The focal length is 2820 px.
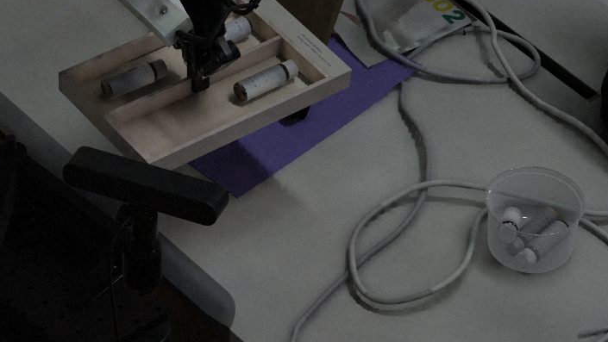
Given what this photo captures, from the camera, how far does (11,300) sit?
3173 mm

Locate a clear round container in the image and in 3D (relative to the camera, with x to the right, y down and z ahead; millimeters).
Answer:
[532, 258], at (264, 102, 3250)

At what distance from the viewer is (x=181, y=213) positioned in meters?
2.90

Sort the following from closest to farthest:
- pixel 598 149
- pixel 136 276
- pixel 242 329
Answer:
pixel 136 276 → pixel 242 329 → pixel 598 149

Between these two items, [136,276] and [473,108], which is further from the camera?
[473,108]

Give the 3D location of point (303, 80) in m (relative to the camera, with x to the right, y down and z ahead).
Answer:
(-0.001, -0.105, 3.250)

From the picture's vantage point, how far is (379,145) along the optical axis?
3425 mm

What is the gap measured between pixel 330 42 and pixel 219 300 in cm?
46.9

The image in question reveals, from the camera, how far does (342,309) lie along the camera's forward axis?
3223 mm

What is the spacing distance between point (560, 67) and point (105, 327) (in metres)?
0.74

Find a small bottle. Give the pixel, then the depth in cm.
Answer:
[262, 80], 321.3 cm

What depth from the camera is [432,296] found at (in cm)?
324.2

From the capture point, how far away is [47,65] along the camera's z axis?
3.51m

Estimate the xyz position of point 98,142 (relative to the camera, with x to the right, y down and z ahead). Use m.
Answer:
(-0.249, -0.034, 3.414)

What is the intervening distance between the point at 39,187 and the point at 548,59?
0.79 meters

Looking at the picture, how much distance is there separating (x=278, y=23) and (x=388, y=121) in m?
0.25

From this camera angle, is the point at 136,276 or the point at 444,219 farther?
the point at 444,219

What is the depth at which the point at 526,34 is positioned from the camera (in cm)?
358.0

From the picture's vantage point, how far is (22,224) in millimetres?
3246
